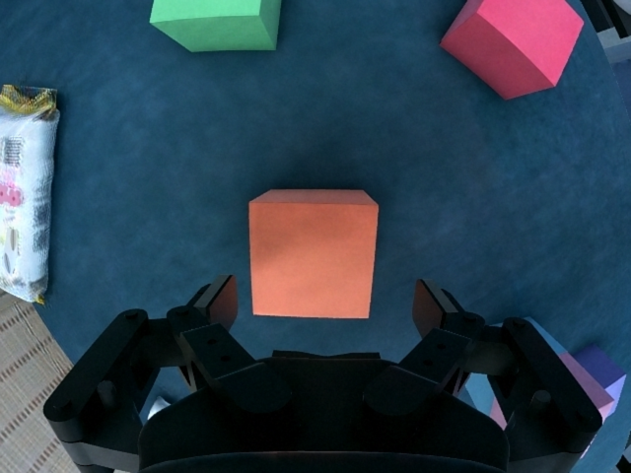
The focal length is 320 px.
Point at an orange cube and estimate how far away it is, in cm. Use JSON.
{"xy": [331, 277], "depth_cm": 18.4}
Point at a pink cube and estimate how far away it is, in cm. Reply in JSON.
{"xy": [503, 39], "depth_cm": 14.9}
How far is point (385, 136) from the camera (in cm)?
22.9
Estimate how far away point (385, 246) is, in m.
0.250
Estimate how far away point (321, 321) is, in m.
0.268
